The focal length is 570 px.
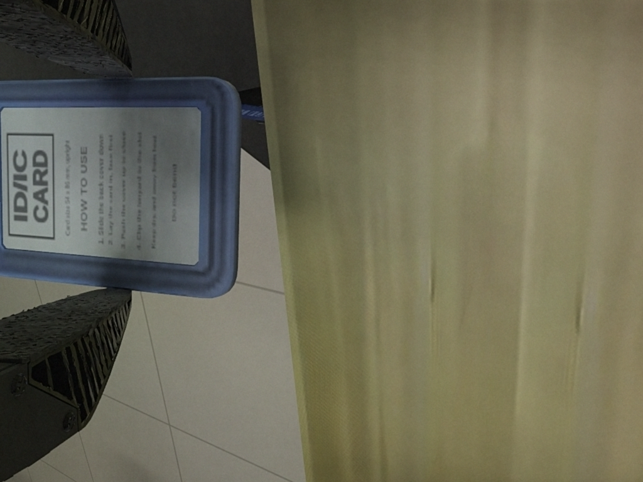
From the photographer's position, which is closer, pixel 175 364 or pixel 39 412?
pixel 39 412

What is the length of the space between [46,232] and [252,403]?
1453 millimetres

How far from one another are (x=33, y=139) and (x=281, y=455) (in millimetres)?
1527

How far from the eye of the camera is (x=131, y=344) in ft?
6.001

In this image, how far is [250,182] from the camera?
4.236 ft

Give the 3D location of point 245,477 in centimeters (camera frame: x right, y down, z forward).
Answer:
(-23.0, 71.3, 172.8)

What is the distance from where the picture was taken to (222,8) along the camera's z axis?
0.513m

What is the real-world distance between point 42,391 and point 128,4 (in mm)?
377

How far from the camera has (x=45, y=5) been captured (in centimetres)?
12.6

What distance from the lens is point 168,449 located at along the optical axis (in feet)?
6.345

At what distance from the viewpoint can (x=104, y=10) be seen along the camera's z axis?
0.155 metres

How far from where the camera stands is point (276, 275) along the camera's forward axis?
134.8 centimetres

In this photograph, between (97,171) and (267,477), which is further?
(267,477)

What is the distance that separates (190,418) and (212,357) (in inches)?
12.13

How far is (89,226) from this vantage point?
7.56 inches

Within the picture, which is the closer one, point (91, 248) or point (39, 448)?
point (39, 448)

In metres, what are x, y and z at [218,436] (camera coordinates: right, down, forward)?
(-0.310, 0.591, 1.731)

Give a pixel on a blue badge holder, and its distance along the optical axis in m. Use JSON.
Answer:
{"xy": [95, 179], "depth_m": 0.190}
